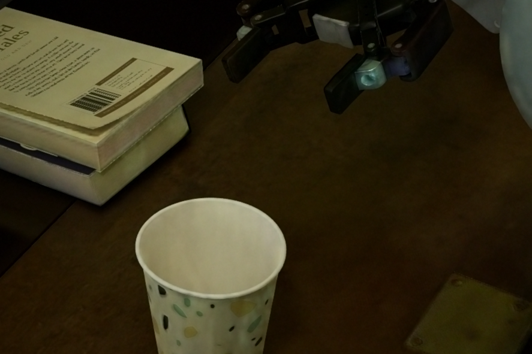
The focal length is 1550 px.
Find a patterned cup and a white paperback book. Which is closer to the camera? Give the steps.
Patterned cup: pixel (195, 303), depth ≈ 88.9 cm
White paperback book: pixel (57, 112), depth ≈ 109.6 cm
Depths: 88.9 < 109.6
Closer: patterned cup
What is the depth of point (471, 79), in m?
1.235
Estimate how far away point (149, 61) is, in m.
1.158
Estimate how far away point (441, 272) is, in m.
1.061
